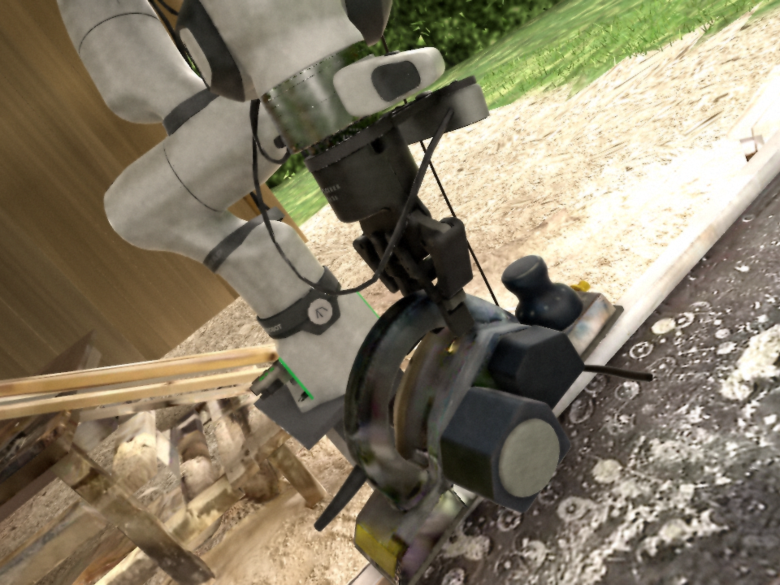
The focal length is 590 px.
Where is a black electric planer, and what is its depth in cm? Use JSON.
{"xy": [476, 430], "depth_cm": 43.4}
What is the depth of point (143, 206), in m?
0.706
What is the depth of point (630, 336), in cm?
58.0
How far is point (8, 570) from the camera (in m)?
1.452
